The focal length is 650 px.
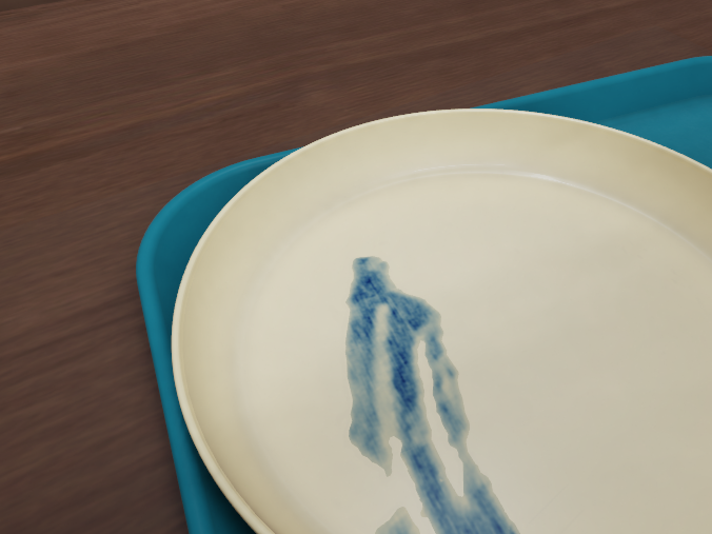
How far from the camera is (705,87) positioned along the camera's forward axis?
0.947 feet

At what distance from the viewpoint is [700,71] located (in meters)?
0.287

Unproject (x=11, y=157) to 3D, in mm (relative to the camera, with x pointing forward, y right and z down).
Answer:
(273, -142, -46)

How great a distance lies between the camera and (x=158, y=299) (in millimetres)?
188

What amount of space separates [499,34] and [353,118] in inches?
4.72

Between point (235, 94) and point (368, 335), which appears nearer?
point (368, 335)

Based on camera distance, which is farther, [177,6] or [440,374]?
[177,6]

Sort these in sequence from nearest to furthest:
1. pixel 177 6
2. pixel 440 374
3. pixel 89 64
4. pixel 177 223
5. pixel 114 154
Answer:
1. pixel 440 374
2. pixel 177 223
3. pixel 114 154
4. pixel 89 64
5. pixel 177 6

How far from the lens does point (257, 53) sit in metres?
0.338

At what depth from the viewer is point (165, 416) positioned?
0.160 m

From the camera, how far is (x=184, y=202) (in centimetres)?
21.9

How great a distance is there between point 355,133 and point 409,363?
9.4cm

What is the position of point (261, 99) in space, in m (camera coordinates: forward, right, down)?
(0.304, -0.044, -0.079)

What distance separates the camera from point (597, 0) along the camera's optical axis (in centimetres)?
38.6

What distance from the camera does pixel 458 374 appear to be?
178 millimetres

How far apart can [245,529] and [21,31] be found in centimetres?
32.3
